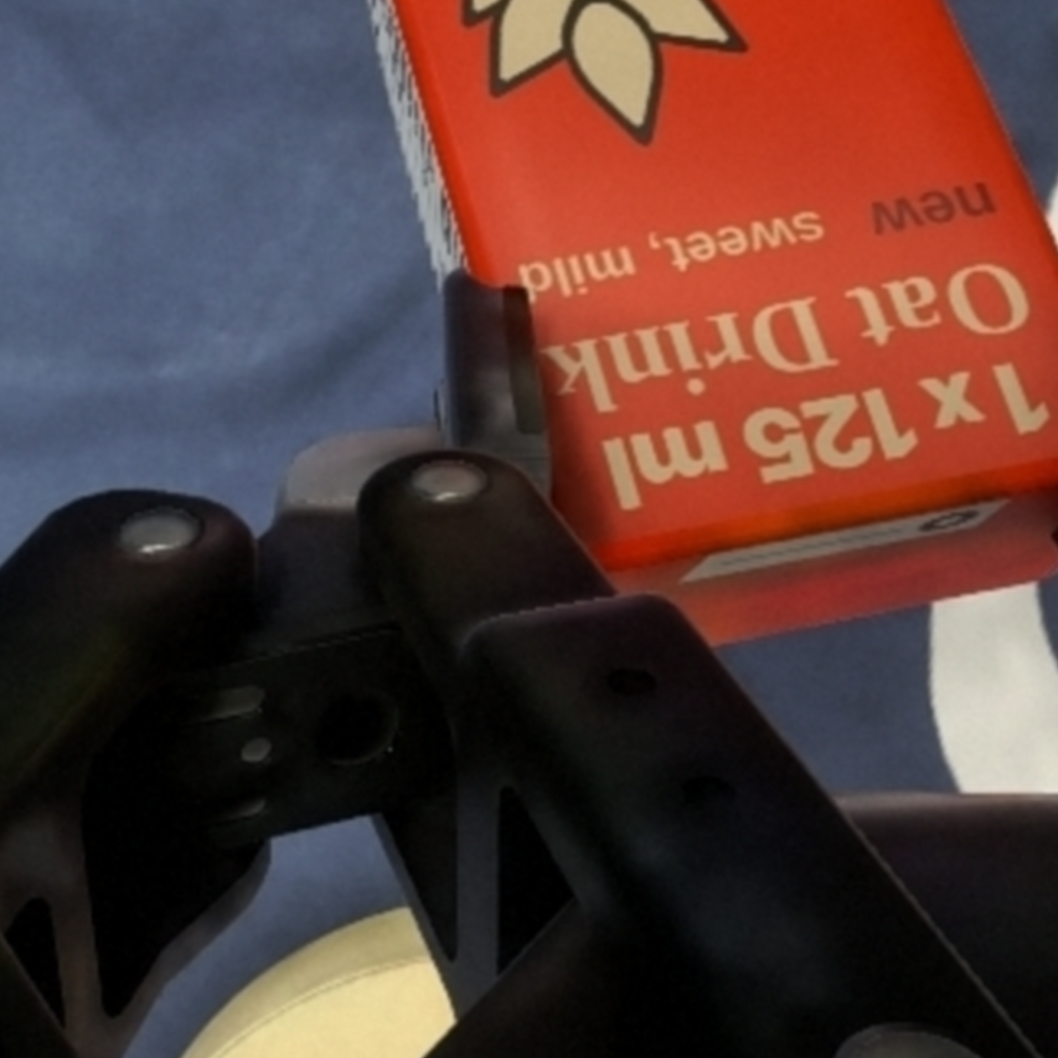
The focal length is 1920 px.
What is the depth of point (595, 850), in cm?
8.6
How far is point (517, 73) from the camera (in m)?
0.17
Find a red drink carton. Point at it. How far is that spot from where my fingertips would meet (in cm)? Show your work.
Where the fingertips would meet: pixel (772, 360), depth: about 17.0 cm
Red drink carton: pixel (684, 200), depth: about 16.1 cm
Forward = object depth - fingertip depth = 16.1 - 17.0 = -0.9 cm
Right of the fingertips: about -0.9 cm
Down from the fingertips: about -1.3 cm
Straight-line distance = sqrt(forward^2 + right^2 + down^2) = sqrt((-0.9)^2 + (-0.9)^2 + (-1.3)^2) = 1.8 cm
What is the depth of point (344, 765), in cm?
12.3
